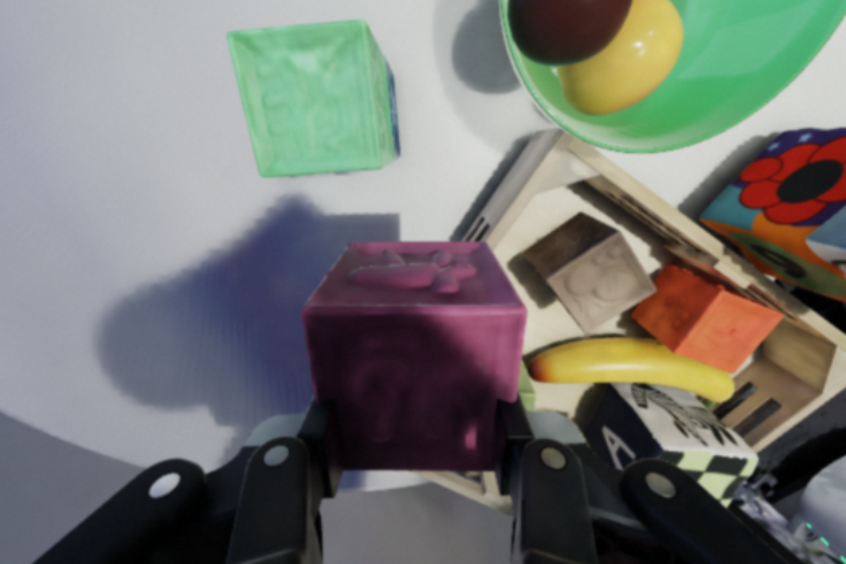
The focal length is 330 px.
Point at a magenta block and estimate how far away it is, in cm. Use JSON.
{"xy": [403, 407], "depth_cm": 8.7}
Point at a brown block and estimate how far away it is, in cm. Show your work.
Pixel: (596, 284)
Edges: (560, 225), (620, 312)
Span in the image = √((620 − 560)² + (312 − 225)²) = 106 px
True span ≈ 7.5 cm
Distance from the camera = focal length × true span ÷ span in the image = 330 × 7.5 ÷ 106 = 23.3 cm
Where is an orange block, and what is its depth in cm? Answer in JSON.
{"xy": [724, 321], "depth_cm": 22.6}
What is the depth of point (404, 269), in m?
0.10
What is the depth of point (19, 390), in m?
0.32
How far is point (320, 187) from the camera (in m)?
0.25
